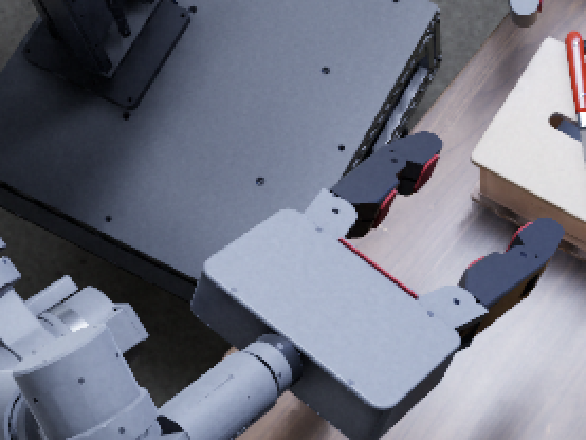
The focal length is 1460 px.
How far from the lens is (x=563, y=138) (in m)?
1.38

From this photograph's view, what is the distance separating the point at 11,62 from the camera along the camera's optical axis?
2123 mm

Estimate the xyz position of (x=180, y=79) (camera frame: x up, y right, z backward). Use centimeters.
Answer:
(19.9, -15.8, -208.4)

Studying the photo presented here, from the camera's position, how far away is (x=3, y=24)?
8.609 feet

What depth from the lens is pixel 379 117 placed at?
205.2cm

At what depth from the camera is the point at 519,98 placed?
1394 millimetres

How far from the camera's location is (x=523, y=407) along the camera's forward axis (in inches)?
55.22

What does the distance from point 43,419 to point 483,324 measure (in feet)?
1.27

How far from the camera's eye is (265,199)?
2005 mm

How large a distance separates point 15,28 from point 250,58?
27.37 inches

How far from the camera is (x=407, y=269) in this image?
4.804 feet

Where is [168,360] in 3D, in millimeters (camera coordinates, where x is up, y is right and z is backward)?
(-227, -201, -2373)

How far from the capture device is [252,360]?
1010mm

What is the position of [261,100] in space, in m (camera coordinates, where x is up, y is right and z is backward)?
(0.168, -0.044, -2.058)
